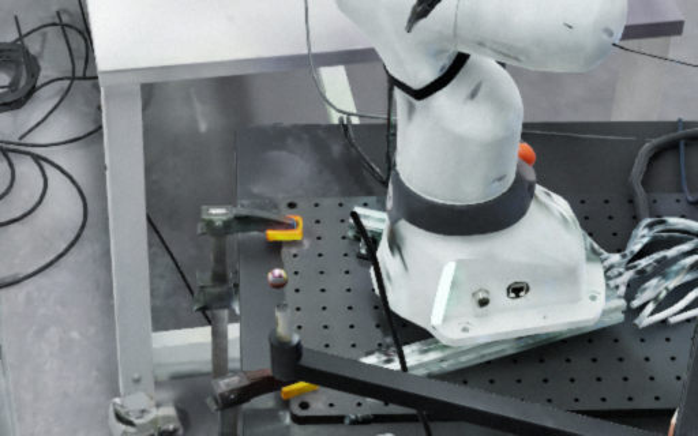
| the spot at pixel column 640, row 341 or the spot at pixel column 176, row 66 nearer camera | spot at pixel column 640, row 341 |
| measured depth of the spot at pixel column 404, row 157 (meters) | 1.60 |
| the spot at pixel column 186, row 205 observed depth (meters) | 3.14 |
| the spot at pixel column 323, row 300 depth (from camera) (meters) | 1.76 |
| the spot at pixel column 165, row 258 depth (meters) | 3.04 |
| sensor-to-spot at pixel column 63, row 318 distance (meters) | 2.92 |
